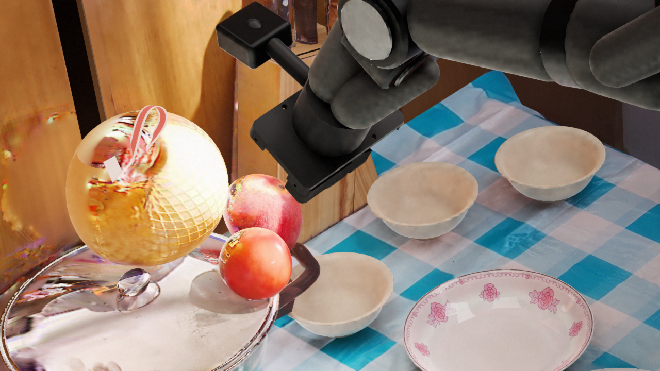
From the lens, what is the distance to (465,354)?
184.7 centimetres

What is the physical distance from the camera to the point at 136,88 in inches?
74.69

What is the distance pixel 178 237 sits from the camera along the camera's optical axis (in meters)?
1.807

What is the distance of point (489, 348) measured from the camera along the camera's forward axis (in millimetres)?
1850

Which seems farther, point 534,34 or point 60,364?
point 60,364

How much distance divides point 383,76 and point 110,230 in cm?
52.0

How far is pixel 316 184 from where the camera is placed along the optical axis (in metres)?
1.417

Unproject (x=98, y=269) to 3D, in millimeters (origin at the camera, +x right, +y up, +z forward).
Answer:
(-222, -81, 1878)

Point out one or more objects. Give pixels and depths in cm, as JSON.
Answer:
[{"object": "round yellow ball", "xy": [145, 173], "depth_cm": 177.8}, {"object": "dark brown handled utensil", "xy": [304, 7], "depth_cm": 196.5}, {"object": "red tomato", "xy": [270, 267], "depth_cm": 179.2}, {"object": "cream bowl", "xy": [538, 154], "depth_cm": 208.2}]

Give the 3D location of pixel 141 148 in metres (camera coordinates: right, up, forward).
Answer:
(-0.172, 0.034, 1.786)

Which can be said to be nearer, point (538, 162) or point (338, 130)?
point (338, 130)

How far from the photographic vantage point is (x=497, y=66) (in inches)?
48.35

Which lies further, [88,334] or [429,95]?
[429,95]

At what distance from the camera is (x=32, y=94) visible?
72.31 inches

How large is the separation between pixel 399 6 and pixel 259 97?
70.6 cm

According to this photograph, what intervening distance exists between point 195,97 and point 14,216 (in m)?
0.220

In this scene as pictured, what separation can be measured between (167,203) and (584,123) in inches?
32.10

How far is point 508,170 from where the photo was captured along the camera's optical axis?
2.052 m
